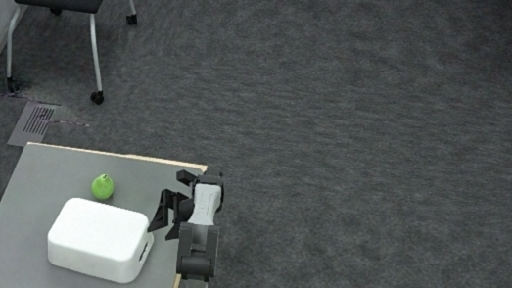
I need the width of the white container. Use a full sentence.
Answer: The real width of the white container is about 0.29 meters.
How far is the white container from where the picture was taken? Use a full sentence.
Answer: The distance between the lens and the white container is 2.18 meters.
